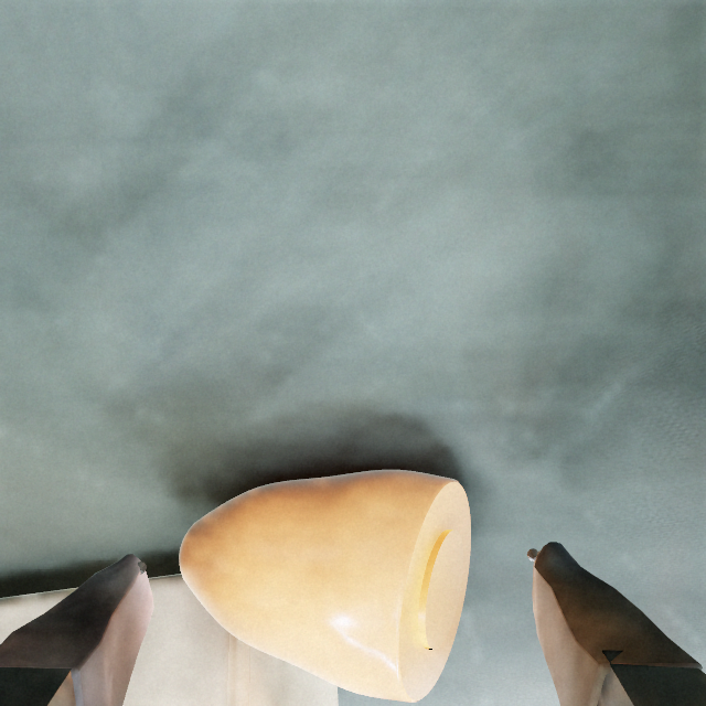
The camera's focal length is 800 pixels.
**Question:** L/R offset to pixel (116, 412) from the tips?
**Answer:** Left 3.4 cm.

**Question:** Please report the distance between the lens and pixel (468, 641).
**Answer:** 20.9 cm.

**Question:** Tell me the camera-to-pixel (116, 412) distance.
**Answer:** 12.2 cm.

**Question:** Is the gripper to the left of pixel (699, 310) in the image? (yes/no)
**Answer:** Yes.

